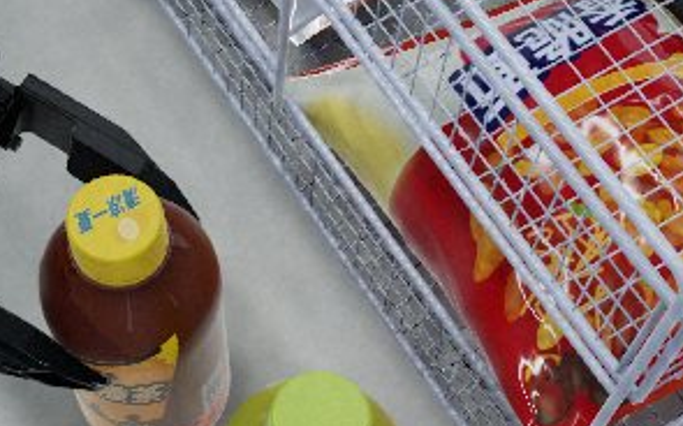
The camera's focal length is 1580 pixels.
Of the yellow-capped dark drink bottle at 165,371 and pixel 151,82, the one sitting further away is pixel 151,82.
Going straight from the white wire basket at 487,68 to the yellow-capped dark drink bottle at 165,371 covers 6 inches.
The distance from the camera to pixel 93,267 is 18 inches.
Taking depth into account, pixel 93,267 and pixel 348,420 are 3 inches apart.
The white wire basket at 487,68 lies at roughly 17 inches from the camera.
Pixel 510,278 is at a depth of 21 inches.
